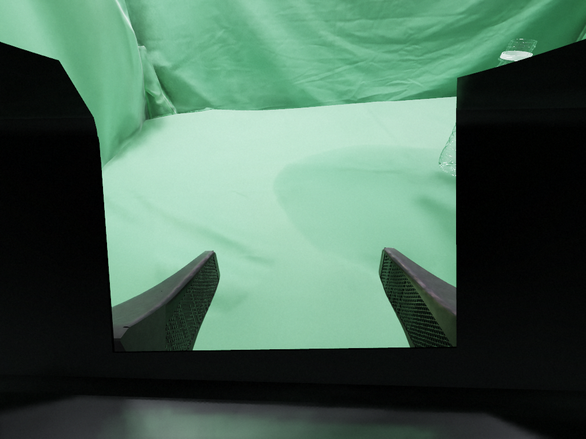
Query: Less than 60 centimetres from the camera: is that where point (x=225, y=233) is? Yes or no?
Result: yes
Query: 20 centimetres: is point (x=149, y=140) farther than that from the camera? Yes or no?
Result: yes
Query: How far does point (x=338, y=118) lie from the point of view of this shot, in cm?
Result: 57.0
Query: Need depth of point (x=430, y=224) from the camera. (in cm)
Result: 30.9
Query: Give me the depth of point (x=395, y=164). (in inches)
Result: 16.3
